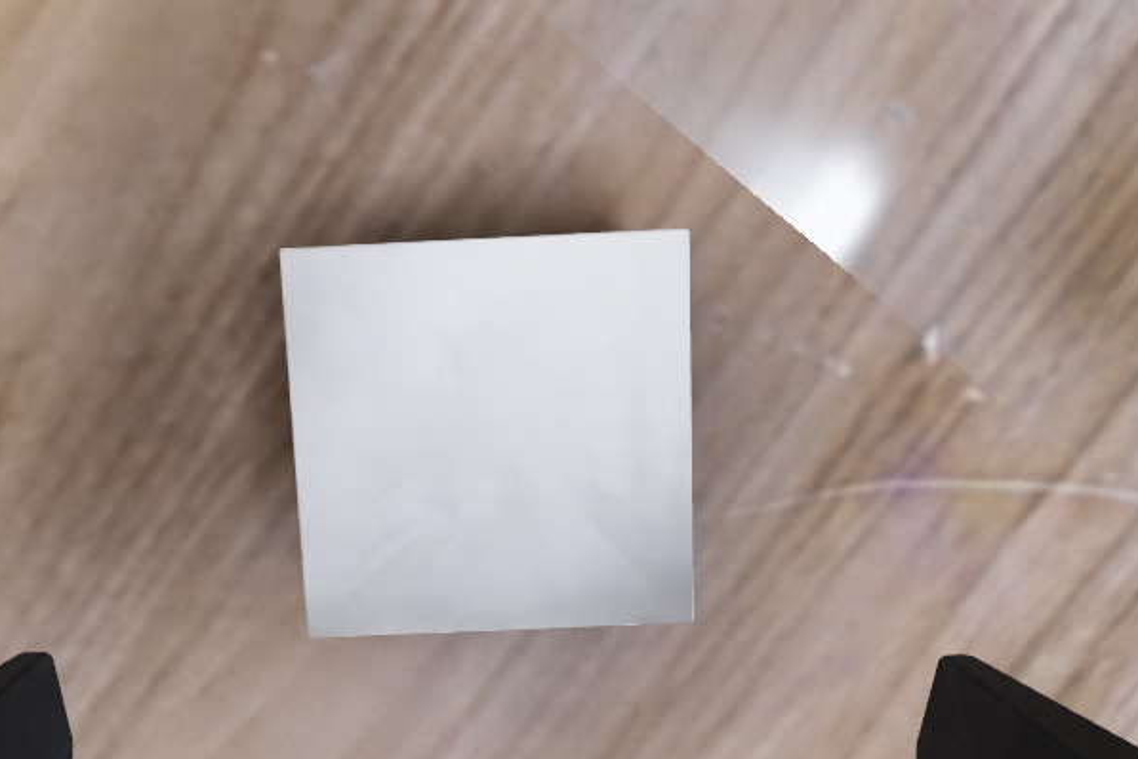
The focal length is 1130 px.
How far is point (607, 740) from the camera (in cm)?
21.5
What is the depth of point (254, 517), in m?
0.208
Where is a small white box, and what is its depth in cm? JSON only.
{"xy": [422, 483], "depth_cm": 15.2}
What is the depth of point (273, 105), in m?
0.195
